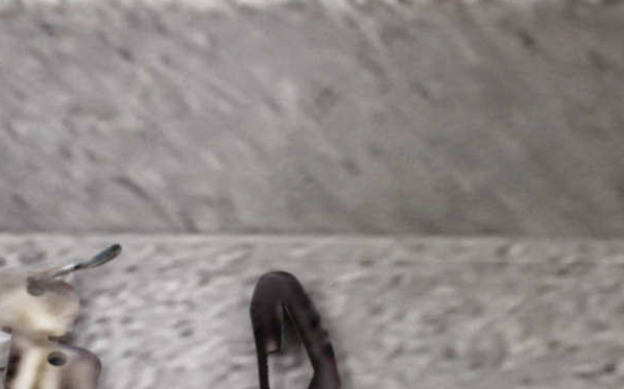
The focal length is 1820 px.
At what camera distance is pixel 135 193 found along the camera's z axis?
0.46m

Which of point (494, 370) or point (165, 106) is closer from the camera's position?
point (494, 370)

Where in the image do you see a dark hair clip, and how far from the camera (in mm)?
(324,387), 400 mm

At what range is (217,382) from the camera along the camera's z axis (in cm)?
41.4

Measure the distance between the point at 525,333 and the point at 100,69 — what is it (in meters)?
0.12

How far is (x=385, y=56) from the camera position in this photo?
1.398 ft

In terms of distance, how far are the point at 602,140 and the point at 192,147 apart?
0.326ft

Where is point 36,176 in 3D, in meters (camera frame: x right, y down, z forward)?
(-0.069, -0.004, 0.458)

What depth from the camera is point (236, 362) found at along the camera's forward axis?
0.42m

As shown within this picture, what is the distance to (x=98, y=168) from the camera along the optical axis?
0.45 metres

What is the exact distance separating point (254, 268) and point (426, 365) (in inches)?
2.24

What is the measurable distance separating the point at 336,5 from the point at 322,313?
73mm

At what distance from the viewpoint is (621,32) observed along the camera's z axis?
0.41m

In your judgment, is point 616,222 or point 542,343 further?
point 616,222

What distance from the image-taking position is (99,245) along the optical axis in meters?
0.46

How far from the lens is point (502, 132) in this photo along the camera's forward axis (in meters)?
0.43

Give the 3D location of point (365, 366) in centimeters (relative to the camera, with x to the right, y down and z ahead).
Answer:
(1.2, 3.9, 41.5)
